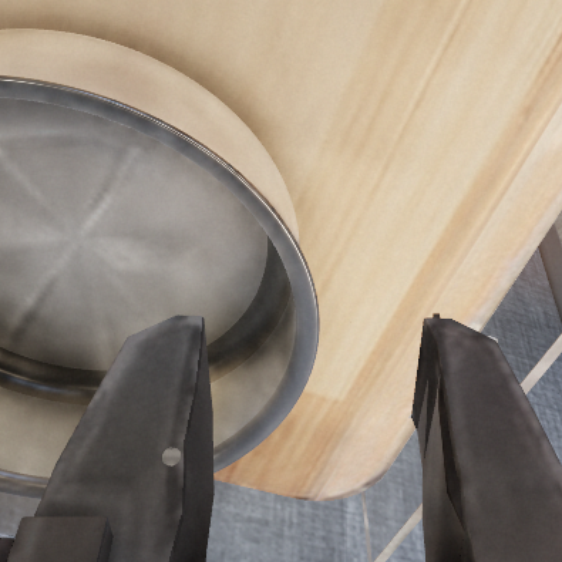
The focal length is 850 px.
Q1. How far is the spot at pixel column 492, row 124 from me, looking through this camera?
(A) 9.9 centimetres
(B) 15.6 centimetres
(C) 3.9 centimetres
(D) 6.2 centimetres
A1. (B) 15.6 centimetres

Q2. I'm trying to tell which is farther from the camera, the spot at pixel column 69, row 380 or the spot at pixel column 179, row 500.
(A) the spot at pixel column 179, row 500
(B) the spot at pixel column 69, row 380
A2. (B) the spot at pixel column 69, row 380

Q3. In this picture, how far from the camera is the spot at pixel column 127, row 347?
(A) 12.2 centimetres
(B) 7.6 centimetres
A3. (A) 12.2 centimetres

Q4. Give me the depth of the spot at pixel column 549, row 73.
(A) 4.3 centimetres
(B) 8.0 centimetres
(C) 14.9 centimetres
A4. (C) 14.9 centimetres

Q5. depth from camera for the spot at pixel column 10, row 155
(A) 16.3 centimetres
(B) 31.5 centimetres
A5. (A) 16.3 centimetres

